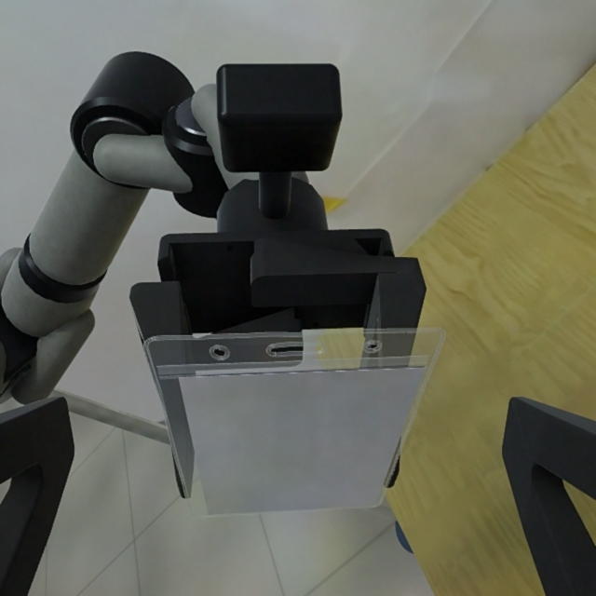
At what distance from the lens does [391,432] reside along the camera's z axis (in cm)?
18.8

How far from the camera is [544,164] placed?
694mm

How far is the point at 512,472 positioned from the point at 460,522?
0.510m

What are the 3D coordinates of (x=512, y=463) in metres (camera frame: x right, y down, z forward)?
(0.043, 0.033, 0.117)

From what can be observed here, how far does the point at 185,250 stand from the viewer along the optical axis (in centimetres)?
25.4

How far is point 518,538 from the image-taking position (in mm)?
534

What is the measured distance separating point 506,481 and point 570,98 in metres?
0.460

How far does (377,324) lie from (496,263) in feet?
1.593

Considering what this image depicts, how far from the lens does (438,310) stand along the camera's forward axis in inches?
27.96

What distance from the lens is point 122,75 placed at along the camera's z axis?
333mm

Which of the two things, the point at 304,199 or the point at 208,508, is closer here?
the point at 208,508

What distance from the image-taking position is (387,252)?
25.3 centimetres

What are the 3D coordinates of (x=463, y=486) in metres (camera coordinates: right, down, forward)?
(0.166, 0.189, 0.592)

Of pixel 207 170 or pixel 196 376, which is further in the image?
pixel 207 170

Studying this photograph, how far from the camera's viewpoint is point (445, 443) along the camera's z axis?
62.6 centimetres

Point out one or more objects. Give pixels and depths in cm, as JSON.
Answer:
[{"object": "white id card", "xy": [250, 454], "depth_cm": 19.3}]

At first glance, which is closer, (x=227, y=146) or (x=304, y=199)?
(x=227, y=146)

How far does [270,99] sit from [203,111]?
12.3 centimetres
